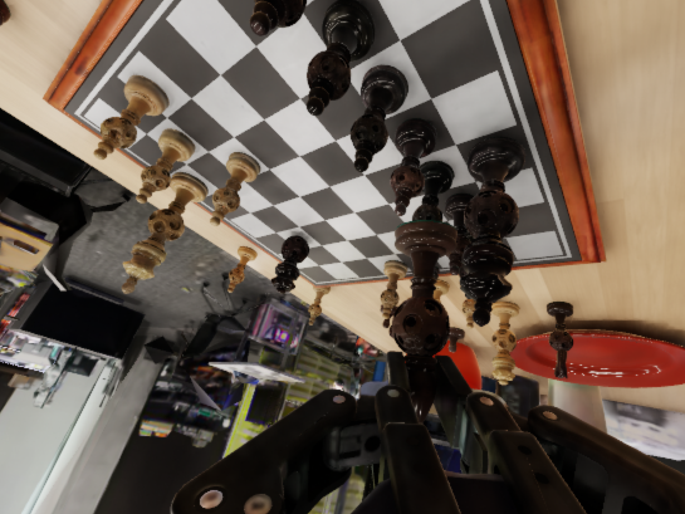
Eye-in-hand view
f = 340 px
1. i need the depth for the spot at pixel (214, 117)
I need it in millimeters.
The camera is separated from the spot at pixel (214, 117) by 273 mm.
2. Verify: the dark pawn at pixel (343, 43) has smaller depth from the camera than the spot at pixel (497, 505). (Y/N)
N.
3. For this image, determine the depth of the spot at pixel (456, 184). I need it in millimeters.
The spot at pixel (456, 184) lies at roughly 267 mm from the camera.
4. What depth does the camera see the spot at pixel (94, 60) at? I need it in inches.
In camera coordinates, the spot at pixel (94, 60) has a depth of 10.0 in.
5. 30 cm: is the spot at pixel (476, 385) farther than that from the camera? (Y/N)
Y.
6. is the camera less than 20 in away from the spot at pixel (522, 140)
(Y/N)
Y.
